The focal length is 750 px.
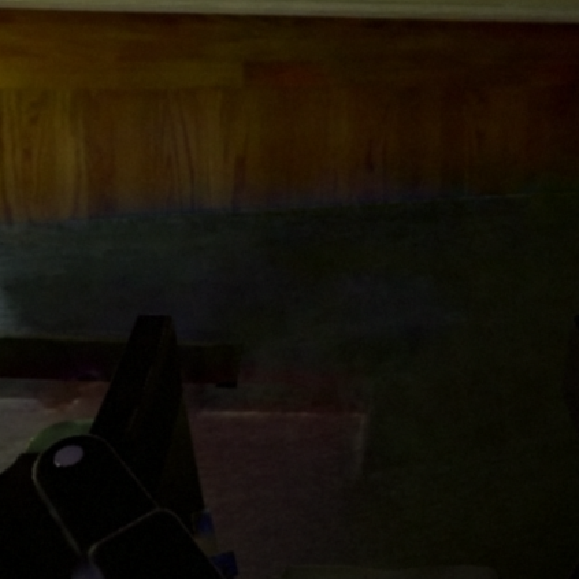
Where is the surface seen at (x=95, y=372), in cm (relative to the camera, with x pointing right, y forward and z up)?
(-34.7, 139.5, -14.9)

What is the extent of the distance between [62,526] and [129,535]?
0.048 feet

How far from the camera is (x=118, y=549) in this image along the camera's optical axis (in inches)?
4.07

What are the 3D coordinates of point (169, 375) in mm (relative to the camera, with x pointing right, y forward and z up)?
(-24, 157, -17)

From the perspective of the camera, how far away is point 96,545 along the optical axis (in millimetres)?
106

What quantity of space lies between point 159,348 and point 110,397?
0.016 metres

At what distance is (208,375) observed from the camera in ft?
4.740

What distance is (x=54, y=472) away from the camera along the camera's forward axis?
121mm

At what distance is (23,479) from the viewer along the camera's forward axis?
5.01 inches

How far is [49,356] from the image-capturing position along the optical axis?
1371 millimetres

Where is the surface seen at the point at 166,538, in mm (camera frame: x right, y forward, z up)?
(-16, 104, -33)

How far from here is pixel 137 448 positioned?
5.30 inches

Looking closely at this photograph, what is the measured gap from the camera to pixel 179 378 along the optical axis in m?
0.168

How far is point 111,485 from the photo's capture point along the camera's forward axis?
0.387 ft
